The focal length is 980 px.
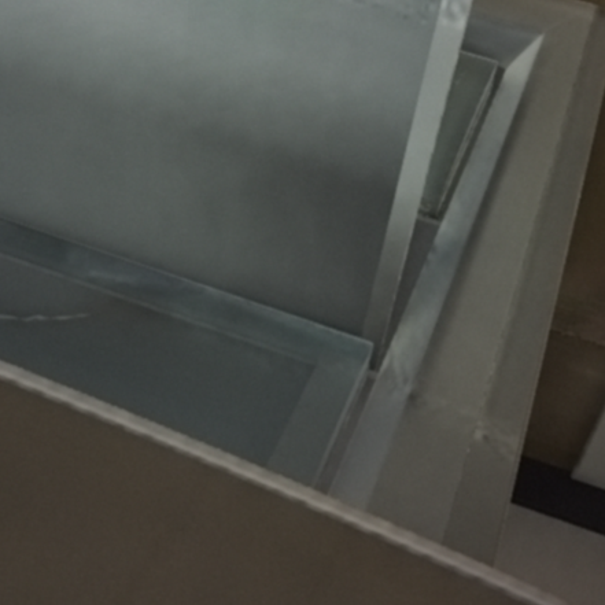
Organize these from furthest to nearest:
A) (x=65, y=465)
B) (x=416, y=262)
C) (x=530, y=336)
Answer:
(x=416, y=262), (x=530, y=336), (x=65, y=465)

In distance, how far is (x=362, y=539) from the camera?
0.255 metres

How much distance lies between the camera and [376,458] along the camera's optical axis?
1.258 ft

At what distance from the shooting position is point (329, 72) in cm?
54.5

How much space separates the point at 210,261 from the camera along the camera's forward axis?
649 millimetres

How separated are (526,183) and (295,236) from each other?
145 mm

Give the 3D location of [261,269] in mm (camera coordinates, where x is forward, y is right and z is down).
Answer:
(638, -27, -21)

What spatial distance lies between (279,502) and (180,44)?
374mm

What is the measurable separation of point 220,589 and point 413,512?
140mm

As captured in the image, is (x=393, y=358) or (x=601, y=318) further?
(x=601, y=318)

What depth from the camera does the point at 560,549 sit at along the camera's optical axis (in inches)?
40.08

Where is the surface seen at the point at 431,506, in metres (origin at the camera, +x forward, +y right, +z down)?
(0.363, 0.048, 0.076)

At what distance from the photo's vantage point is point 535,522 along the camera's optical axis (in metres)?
1.042

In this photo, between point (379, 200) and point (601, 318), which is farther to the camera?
point (601, 318)

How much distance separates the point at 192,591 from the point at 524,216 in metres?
0.347

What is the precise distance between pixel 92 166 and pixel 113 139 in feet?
0.094

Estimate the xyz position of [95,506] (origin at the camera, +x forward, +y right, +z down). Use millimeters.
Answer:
(244, -52, 52)

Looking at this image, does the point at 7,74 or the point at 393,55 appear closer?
the point at 393,55

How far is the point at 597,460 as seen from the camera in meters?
1.034

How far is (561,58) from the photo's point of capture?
68.7 centimetres

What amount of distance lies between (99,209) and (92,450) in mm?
419

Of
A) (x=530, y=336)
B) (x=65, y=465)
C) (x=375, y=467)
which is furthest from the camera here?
(x=530, y=336)

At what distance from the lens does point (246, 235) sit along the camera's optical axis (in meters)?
0.627
